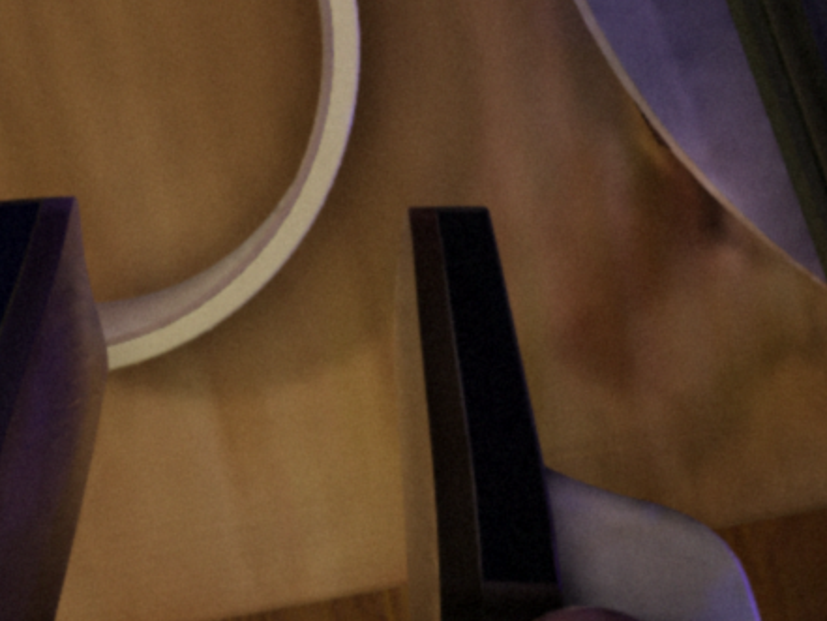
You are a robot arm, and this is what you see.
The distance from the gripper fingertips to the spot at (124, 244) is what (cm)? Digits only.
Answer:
6.7
